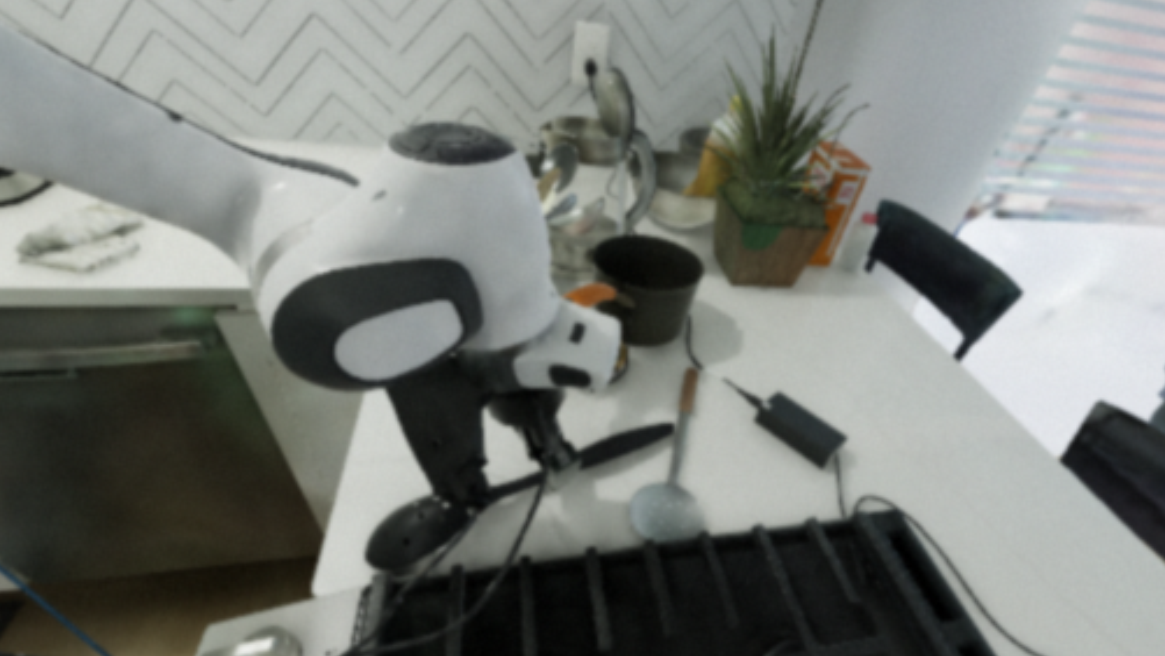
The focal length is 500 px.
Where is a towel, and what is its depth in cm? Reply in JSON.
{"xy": [73, 222], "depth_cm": 76.2}
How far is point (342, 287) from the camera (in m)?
0.260
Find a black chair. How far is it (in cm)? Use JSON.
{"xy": [924, 245], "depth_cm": 123.5}
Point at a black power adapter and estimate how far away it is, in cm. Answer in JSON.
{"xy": [789, 422], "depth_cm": 65.1}
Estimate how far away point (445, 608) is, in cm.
45.8
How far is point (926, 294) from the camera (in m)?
1.235
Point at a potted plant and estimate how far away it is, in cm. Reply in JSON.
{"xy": [759, 222], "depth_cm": 86.1}
